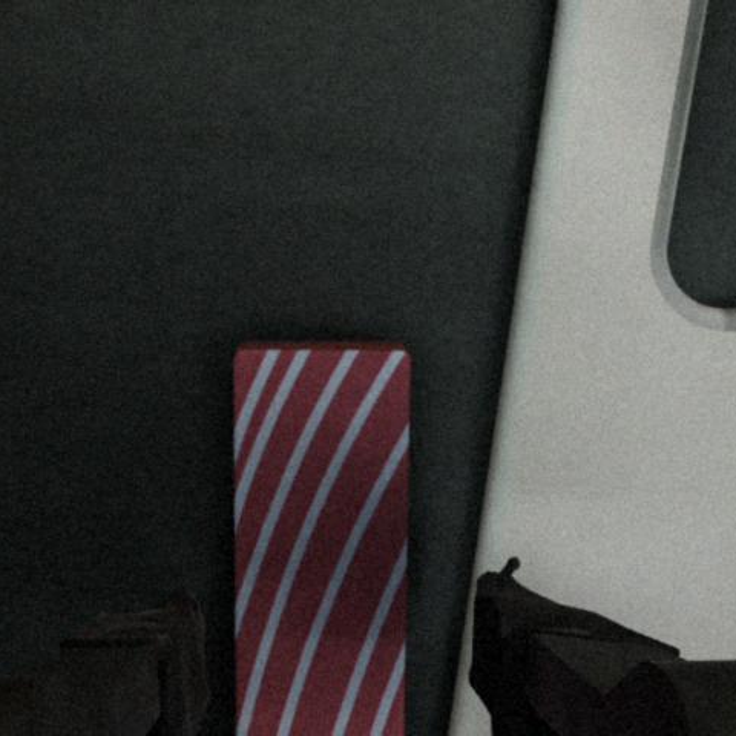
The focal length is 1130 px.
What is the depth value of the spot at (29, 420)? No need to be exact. 18 cm
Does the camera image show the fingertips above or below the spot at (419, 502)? below
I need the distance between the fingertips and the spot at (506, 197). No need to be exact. 7 cm
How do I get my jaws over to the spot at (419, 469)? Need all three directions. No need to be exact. 1 cm right, 2 cm up and 2 cm forward
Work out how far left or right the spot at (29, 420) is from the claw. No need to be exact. 5 cm left
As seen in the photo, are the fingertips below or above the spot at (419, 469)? below
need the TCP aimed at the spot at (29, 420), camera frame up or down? up
